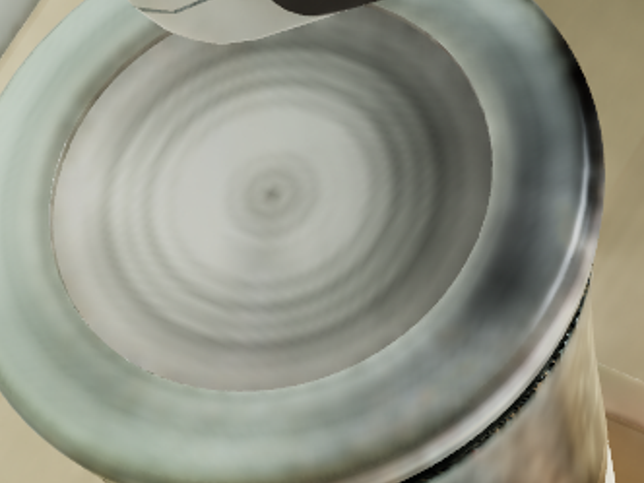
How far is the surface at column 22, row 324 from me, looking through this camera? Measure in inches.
16.0 inches
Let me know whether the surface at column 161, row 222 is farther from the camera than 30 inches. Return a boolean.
false
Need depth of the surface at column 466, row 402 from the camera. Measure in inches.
15.5 inches
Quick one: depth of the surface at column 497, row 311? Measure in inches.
15.6 inches
